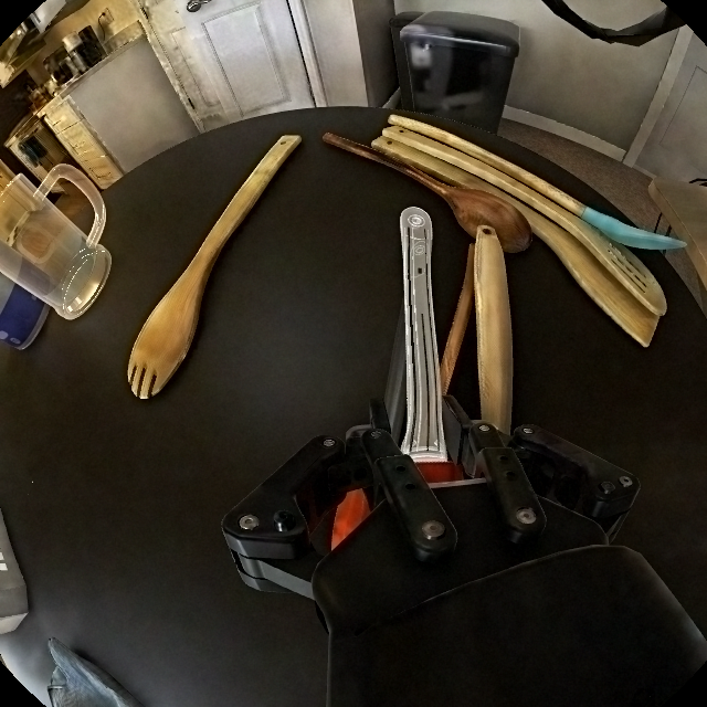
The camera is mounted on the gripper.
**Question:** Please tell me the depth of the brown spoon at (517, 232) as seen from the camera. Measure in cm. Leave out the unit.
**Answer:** 20.3

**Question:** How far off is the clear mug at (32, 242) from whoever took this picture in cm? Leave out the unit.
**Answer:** 17.1

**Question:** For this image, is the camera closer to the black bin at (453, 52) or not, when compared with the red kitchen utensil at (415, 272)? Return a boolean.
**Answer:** false

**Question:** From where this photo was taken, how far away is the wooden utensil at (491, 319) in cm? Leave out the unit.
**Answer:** 17.8

